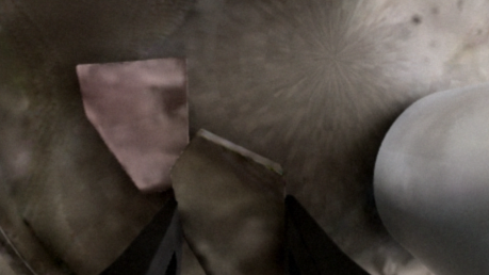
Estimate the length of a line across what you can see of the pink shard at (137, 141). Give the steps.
Actual size ~ 4.6 cm
Opposite edges: (131, 60), (141, 194)
Size in the image = sqrt((141 - 131)**2 + (194 - 60)**2) = 134 px
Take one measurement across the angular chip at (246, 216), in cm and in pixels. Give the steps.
Actual size ~ 2.9 cm
Opposite edges: (180, 218), (284, 216)
Size in the image = sqrt((284 - 180)**2 + (218 - 216)**2) = 104 px
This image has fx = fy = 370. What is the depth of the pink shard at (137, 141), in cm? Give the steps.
Distance = focal length * actual size / size in the image = 370 * 4.6 / 134 = 12.7 cm
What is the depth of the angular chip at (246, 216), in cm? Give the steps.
Distance = focal length * actual size / size in the image = 370 * 2.9 / 104 = 10.3 cm
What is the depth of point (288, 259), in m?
0.099
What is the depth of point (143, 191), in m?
0.130
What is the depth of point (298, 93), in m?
0.146
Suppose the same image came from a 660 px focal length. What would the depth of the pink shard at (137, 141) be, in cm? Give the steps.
Distance = focal length * actual size / size in the image = 660 * 4.6 / 134 = 22.7 cm
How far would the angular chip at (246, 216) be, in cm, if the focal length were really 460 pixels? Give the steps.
Distance = focal length * actual size / size in the image = 460 * 2.9 / 104 = 12.8 cm
